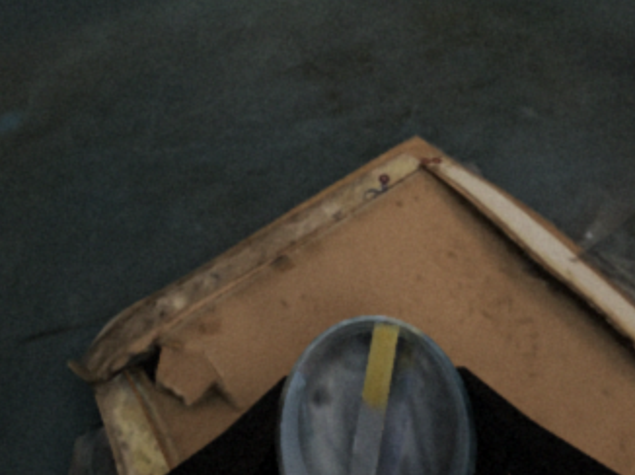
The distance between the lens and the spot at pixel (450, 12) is 28.7 centimeters.
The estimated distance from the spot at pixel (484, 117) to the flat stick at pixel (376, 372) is 21.6 centimeters.
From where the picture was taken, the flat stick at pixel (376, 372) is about 9.3 centimeters away.
